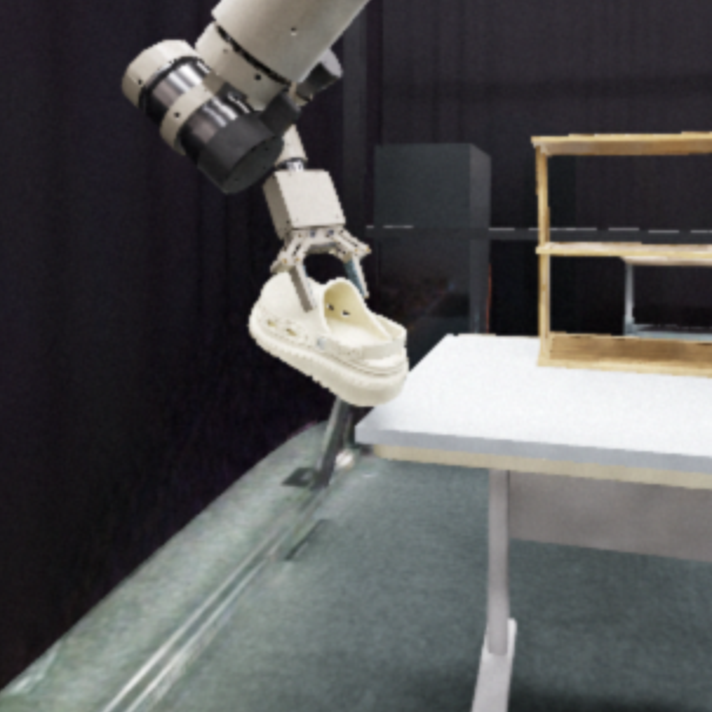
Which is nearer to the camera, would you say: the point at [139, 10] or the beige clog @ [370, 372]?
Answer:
The beige clog @ [370, 372]
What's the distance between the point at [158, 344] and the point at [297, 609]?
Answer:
Around 0.71m
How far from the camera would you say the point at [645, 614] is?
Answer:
Around 1.34m
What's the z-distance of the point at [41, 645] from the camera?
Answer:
Around 1.41m
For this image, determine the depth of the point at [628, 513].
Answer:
Around 1.10m
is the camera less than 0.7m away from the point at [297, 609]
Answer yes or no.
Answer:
No
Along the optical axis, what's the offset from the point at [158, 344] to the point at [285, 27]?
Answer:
Around -1.15m
